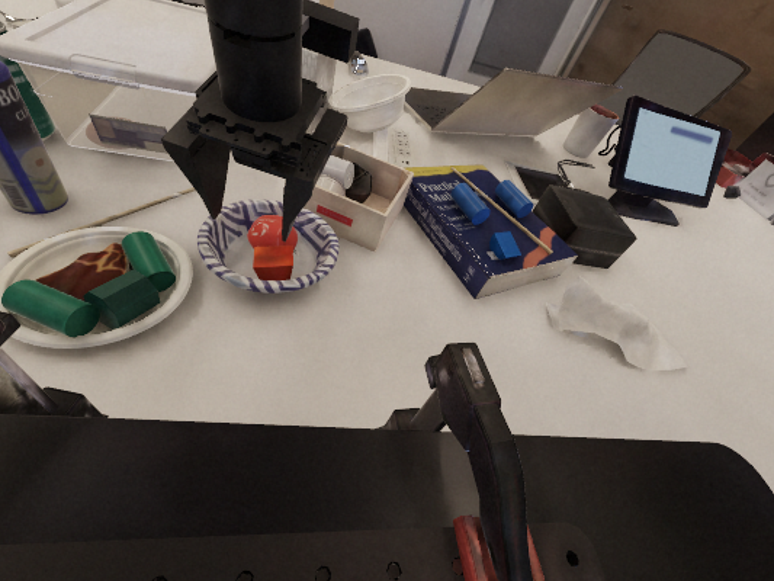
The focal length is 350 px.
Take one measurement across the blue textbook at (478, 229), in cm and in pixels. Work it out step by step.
True size ≈ 25.5 cm
Edges: (416, 167), (531, 282)
Size in pixels = √((531 - 416)² + (282 - 167)²) = 163 px
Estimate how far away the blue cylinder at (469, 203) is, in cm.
51.7
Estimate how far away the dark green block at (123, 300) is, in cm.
30.2
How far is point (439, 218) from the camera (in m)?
0.498
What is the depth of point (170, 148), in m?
0.261
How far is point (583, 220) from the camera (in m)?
0.547
